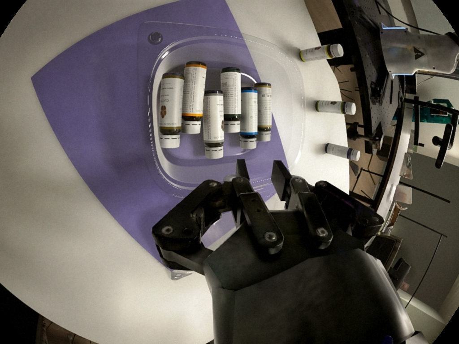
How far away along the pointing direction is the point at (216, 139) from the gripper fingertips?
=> 4.2cm from the fingertips.
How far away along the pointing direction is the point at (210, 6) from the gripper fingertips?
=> 9.3cm from the fingertips.
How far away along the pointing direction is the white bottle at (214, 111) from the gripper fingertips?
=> 4.6cm from the fingertips.
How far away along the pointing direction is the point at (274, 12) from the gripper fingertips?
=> 15.1cm from the fingertips.
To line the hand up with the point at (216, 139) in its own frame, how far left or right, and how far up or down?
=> It's 4.0cm left and 1.7cm up in the gripper's frame.
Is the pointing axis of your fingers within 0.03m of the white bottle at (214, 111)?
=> nope
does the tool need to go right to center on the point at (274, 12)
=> yep
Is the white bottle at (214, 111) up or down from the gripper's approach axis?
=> It's up in the gripper's frame.
